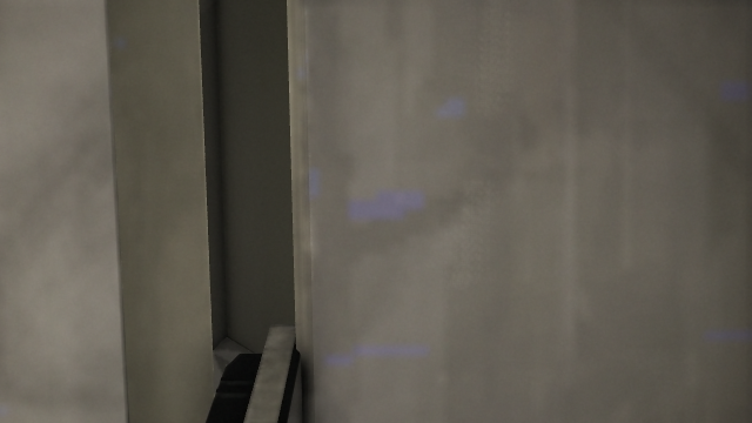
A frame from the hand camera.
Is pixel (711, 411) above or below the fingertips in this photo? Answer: below
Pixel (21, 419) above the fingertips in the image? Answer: no
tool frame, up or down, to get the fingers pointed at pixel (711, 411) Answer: down
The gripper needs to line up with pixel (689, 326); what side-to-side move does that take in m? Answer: right: 0.037 m
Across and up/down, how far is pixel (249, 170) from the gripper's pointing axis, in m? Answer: left: 0.112 m / down: 0.059 m
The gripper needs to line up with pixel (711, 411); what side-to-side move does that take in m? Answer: right: 0.045 m
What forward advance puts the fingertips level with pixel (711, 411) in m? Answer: approximately 0.011 m
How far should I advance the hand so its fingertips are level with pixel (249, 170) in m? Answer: approximately 0.369 m
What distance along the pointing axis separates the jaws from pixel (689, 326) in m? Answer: approximately 0.011 m
